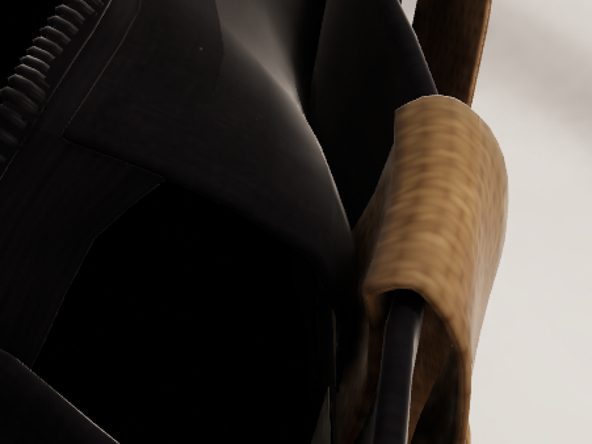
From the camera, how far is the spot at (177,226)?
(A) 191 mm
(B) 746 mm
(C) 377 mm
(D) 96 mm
C
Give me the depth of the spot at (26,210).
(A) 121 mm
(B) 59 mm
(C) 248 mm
A
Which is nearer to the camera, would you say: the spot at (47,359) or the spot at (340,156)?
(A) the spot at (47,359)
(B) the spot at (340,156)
B
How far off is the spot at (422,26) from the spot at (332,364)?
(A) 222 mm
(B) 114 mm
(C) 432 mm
B
